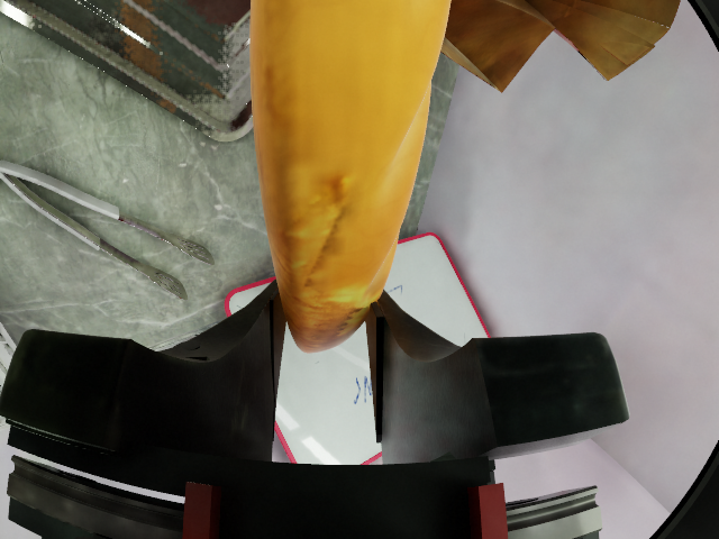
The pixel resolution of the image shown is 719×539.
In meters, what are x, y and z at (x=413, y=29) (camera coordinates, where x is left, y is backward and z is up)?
(-0.009, -0.052, 0.041)

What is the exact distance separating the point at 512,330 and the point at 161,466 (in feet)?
2.214

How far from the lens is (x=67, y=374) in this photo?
0.102 ft

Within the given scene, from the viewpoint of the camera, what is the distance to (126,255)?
0.362 metres

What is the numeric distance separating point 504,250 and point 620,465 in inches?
17.88

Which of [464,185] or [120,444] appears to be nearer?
[120,444]

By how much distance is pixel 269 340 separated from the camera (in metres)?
0.119

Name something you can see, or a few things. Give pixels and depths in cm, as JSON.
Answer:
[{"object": "long yellow-orange food", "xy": [378, 62], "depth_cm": 5.4}]

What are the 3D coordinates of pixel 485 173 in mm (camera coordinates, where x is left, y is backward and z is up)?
(-210, -567, 160)

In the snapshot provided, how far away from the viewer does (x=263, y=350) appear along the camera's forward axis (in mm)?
109

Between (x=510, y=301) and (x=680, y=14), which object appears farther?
(x=510, y=301)

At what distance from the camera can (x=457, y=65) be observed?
508 millimetres

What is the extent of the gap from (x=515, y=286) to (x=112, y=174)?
0.616m

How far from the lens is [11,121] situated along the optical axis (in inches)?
8.13

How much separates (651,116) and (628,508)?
1.961 feet

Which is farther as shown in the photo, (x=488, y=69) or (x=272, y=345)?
(x=488, y=69)

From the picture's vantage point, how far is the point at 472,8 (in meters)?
0.232

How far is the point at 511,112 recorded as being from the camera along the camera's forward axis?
48.4cm
